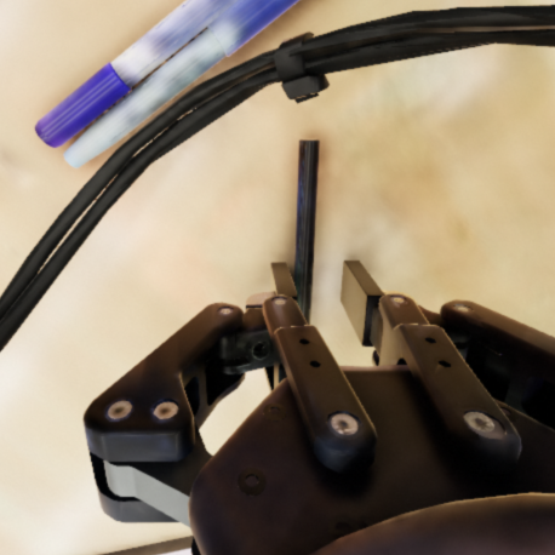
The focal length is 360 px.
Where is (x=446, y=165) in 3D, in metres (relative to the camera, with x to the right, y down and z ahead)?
(0.068, -0.052, 0.158)

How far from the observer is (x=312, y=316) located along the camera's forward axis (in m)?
0.183

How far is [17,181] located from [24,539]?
22.7 cm

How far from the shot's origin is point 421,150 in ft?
0.505

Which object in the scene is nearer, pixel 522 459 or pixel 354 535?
pixel 354 535

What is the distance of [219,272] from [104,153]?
7.2 centimetres

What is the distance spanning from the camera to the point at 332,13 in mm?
127

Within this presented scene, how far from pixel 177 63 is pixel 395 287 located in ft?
0.446

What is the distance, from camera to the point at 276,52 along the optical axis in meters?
0.077

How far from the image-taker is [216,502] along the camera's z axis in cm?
6.5

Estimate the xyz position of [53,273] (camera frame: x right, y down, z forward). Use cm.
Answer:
(-6.6, -0.3, 9.7)

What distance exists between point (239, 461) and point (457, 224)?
144mm

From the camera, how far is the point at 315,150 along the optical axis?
14.1cm

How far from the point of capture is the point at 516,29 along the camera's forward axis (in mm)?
67

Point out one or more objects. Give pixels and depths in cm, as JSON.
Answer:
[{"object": "black pen", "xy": [302, 281], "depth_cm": 16.4}]

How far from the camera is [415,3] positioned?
0.424 feet

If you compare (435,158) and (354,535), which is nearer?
(354,535)

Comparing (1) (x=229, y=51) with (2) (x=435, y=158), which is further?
(2) (x=435, y=158)
